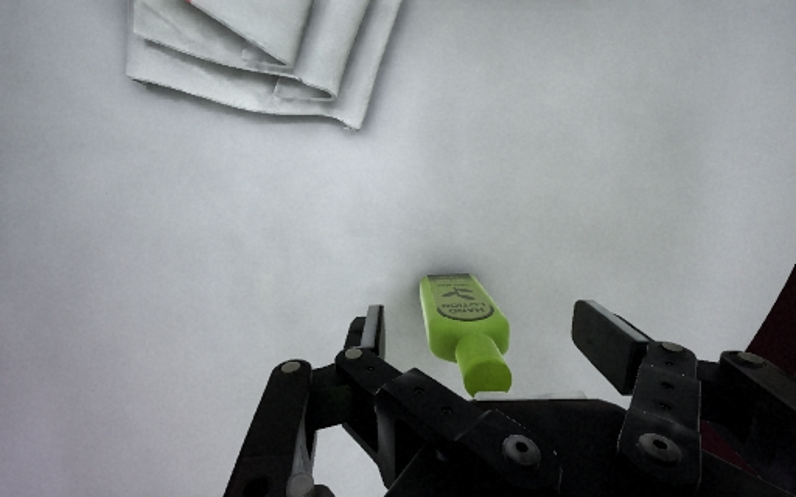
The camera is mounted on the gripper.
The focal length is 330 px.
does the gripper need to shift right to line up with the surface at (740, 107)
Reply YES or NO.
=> YES
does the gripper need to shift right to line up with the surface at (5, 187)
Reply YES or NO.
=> NO
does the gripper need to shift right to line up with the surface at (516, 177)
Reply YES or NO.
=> YES
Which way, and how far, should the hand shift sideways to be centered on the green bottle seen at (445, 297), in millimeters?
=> left: 8 mm
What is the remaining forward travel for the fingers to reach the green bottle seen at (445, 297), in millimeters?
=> 32 mm
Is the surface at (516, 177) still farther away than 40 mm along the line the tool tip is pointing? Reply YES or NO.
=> YES
